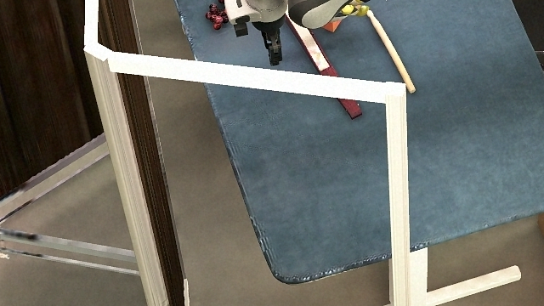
**I want to know how far point (378, 23) is from the camera. Report lengths in cm. Leave out the unit.**
460

**Give me the range from the camera to point (293, 7). Report lengths in cm. Leave out the unit.**
419

**Compare the depth of point (324, 54) and point (533, 37). Which is farther?**
point (533, 37)

**which is nearer, point (527, 15) or point (346, 107)**
point (346, 107)

**Has point (386, 44) got more than 900 centimetres of space between it and the camera?**
no

**Length of the straight line joining point (378, 23) and point (346, 107)? Report lengths in cm. Leave out the unit.**
23

**How far from point (324, 54) is point (386, 44)? Report lengths in cm. Leave out the unit.**
14

**How far is point (527, 15) from point (533, 37)? Report lengths in cm. Leave out the unit.**
7

